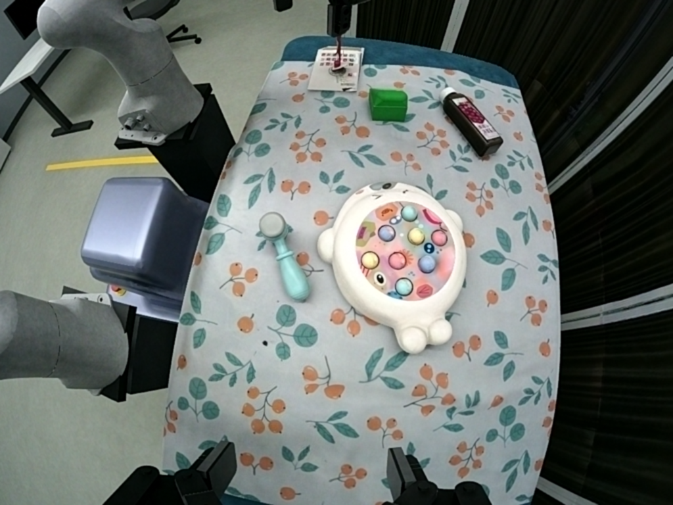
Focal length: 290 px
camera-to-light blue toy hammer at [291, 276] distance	0.399 m
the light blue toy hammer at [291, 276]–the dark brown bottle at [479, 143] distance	0.417 m
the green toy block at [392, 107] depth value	0.494 m
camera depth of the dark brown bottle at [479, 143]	0.481 m
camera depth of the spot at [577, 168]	0.811 m
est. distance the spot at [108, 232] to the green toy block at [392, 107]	0.603 m
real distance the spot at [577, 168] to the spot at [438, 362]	0.987 m
